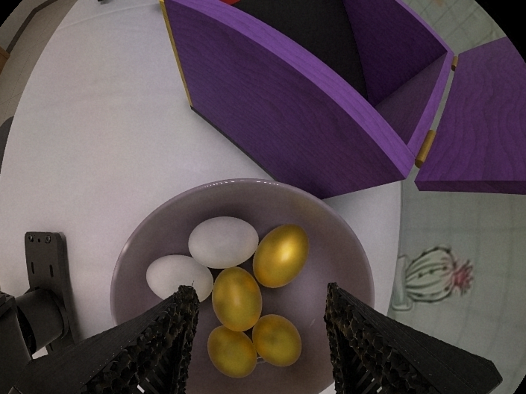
the gold egg near x=235, y=305 distance from fingertips (centimetres) = 7.7
required end effector move to reach the spot at pixel x=48, y=293 (centimetres; use signs: + is right and down and forward) = -23.8, 7.3, 3.1
TCP approach offset of the white egg near x=207, y=243 (centimetres) = 6.7
side shift to align with the spot at pixel x=265, y=327 (centimetres; positive means right) = 0.5
fingertip plane to the spot at pixel x=265, y=327 (centimetres) = 5.0
the spot at pixel x=372, y=146 alignment move from the tool axis (centimetres; positive means right and down) = 4.6, -6.7
fingers to the spot at pixel x=372, y=146 forward along the tool axis (centimetres) = 1.2
